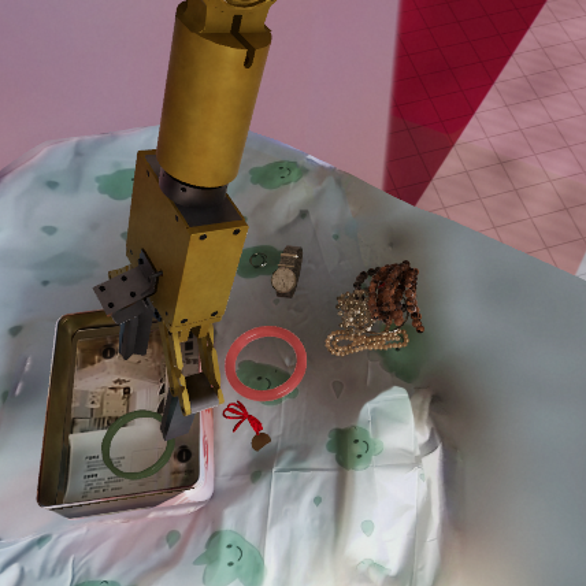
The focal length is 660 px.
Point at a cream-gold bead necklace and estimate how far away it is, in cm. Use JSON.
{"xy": [370, 345], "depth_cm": 69.6}
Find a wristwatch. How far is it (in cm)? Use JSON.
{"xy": [282, 278], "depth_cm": 70.9}
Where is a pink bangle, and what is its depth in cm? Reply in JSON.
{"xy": [277, 392], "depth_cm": 66.8}
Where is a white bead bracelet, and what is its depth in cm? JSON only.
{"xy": [355, 307], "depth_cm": 69.5}
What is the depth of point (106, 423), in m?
0.669
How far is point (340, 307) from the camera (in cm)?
70.7
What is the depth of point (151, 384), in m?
0.690
